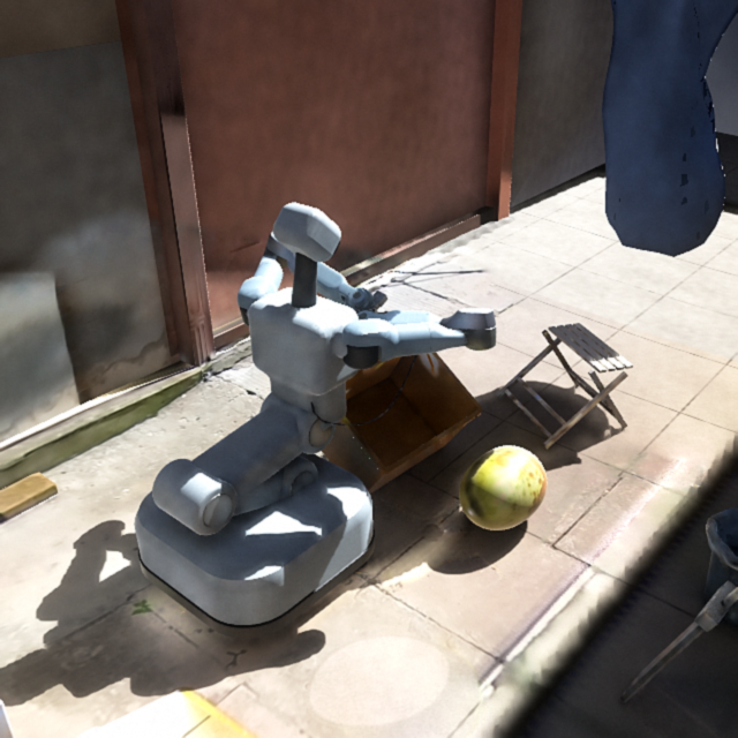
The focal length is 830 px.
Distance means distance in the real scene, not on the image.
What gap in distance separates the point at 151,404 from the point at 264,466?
1142 mm

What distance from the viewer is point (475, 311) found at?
2339 millimetres

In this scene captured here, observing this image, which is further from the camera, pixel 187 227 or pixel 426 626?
pixel 187 227

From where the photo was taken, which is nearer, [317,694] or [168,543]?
[317,694]

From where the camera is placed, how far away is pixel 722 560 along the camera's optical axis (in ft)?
7.460

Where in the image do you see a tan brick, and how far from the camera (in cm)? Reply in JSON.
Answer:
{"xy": [13, 503], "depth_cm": 282.6}

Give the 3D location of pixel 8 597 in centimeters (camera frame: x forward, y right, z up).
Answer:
(250.0, -108.0, -68.6)

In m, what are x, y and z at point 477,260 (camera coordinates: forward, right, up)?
(4.561, 0.596, 0.596)

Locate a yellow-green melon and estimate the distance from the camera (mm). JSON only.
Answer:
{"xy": [510, 472], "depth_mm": 2599}

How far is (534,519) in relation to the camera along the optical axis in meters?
2.760

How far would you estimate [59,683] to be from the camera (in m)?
2.181

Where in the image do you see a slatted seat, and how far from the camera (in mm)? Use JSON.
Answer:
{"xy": [602, 360], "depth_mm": 3075}

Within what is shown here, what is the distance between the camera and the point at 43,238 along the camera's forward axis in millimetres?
2890

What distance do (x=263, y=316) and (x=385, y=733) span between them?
45.12 inches

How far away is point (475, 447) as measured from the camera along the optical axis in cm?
310.9

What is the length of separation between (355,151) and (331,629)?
94.91 inches

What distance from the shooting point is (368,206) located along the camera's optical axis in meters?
4.189

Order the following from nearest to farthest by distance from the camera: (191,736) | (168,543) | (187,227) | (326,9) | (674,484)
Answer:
(191,736), (168,543), (674,484), (187,227), (326,9)

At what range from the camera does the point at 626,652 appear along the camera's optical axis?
89.35 inches

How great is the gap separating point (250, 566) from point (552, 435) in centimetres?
134.5
